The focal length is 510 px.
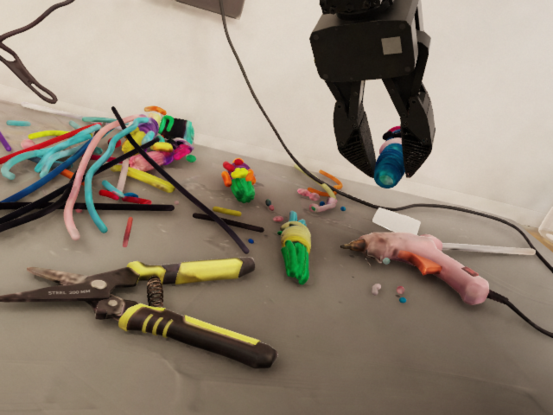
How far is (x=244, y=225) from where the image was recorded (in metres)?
0.526

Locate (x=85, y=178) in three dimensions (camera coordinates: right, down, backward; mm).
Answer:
(-188, -29, -499)

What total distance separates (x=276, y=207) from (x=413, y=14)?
10.98 inches

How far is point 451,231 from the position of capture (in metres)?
0.668

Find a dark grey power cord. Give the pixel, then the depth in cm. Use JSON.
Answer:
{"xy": [255, 98], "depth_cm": 62.2}

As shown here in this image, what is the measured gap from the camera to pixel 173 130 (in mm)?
685

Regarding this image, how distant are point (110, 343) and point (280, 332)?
129mm

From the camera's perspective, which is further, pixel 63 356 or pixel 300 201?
pixel 300 201

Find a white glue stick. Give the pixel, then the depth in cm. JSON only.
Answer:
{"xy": [522, 251], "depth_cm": 65.1}

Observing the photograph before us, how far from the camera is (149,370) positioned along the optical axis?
0.331 m

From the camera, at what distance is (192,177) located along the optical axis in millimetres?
609

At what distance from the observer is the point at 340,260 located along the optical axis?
0.523 meters

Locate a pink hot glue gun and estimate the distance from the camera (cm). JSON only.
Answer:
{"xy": [421, 252], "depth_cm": 53.8}

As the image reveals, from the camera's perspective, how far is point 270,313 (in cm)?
41.6

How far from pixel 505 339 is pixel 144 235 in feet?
1.145

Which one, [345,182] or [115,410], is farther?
[345,182]

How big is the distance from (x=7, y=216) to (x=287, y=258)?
0.790 ft

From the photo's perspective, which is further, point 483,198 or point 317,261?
point 483,198

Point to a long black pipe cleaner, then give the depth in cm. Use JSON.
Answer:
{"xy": [233, 237], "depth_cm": 50.0}

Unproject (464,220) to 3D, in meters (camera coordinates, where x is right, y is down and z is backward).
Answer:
(0.269, 0.019, -0.724)

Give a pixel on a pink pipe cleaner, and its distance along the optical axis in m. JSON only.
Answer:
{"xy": [68, 208], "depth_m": 0.444}

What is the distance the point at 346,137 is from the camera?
0.474 m
